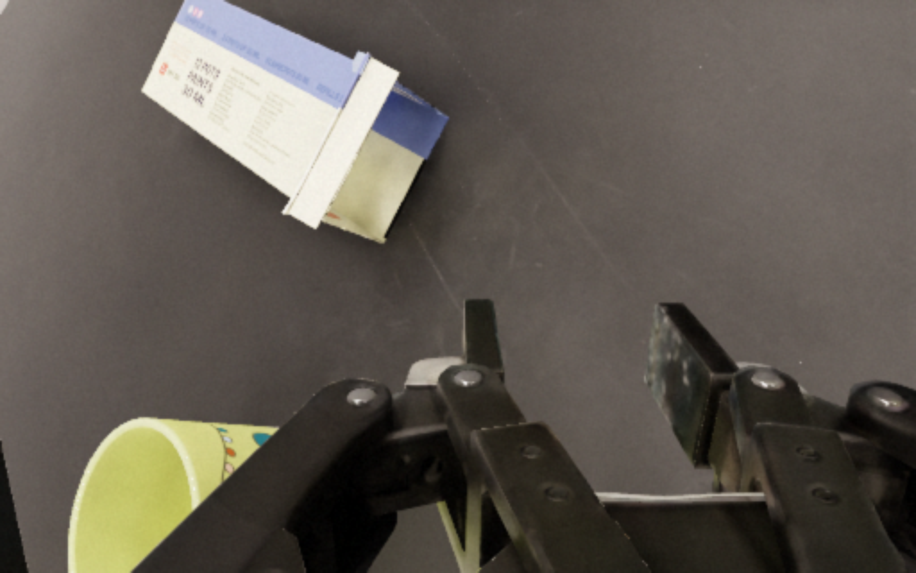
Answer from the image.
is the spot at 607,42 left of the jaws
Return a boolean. False
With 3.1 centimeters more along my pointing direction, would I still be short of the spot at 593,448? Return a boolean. True
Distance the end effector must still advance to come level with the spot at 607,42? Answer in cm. 16.7 centimeters ahead.
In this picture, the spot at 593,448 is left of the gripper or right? Confirmed: right.
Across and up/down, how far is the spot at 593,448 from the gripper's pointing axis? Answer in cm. Go 2.6 centimeters right and 8.3 centimeters down.
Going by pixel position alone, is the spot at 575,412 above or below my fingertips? In the picture, the spot at 575,412 is below the fingertips.
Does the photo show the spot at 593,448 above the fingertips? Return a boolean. False.
